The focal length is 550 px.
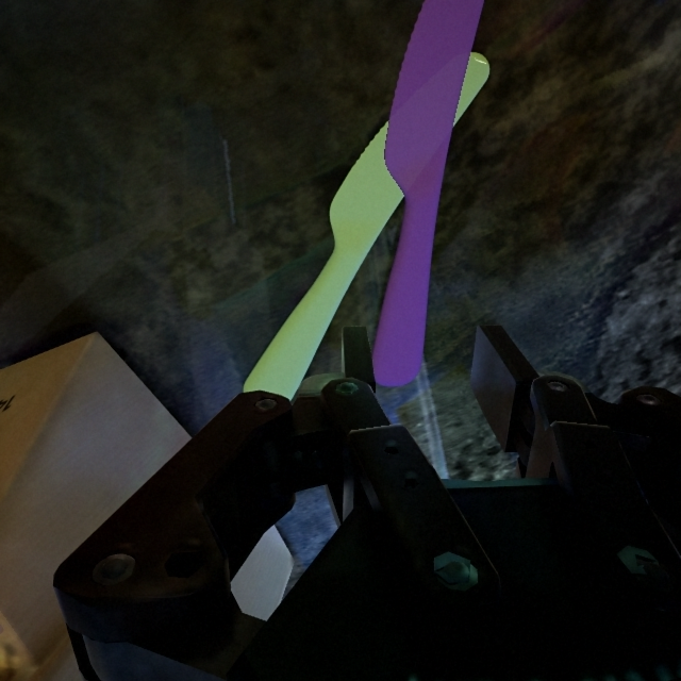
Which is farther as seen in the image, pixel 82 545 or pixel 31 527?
pixel 31 527

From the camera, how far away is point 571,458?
0.312 ft

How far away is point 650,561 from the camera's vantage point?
7.5 cm

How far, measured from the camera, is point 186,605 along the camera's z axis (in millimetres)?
76

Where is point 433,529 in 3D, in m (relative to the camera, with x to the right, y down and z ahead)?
(0.014, 0.028, 0.081)

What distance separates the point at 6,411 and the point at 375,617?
191 mm

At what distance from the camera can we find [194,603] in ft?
0.250

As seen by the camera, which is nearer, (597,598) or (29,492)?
(597,598)

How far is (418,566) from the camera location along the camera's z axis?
7.4 cm

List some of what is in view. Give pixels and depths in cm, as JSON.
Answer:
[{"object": "yellow-green plastic knife", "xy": [283, 363], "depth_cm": 24.5}]

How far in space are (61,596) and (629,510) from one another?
8.3 cm

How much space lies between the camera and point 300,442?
120mm

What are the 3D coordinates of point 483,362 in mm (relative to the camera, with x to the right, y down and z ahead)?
(42, 6, 162)

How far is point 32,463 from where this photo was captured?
7.14 inches

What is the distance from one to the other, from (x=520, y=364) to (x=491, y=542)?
0.066 m

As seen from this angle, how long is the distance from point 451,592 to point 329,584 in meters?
0.019

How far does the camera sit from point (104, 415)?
0.727ft

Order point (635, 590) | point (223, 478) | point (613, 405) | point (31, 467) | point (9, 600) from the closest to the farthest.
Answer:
point (635, 590) < point (223, 478) < point (613, 405) < point (9, 600) < point (31, 467)
